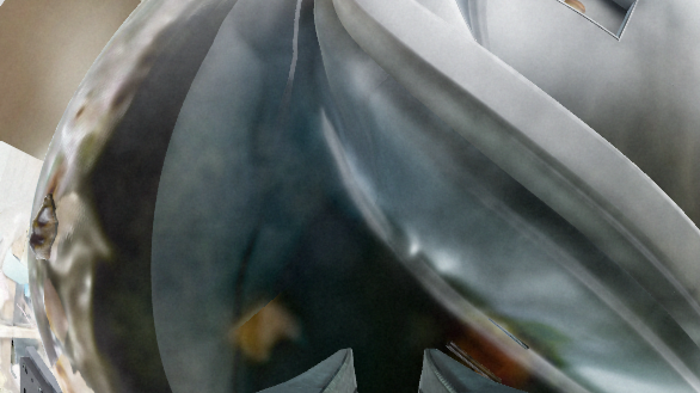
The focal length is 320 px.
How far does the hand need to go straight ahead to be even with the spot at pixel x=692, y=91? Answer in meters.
0.030
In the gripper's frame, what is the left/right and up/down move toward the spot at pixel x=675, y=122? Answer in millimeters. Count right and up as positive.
136, 81
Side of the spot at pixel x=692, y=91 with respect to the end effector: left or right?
right
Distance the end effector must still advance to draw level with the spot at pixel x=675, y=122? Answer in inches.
1.2
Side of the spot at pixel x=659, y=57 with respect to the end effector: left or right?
right
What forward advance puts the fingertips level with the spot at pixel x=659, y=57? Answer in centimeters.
3.8
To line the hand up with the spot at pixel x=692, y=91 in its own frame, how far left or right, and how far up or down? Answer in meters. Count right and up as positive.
0.156, 0.099
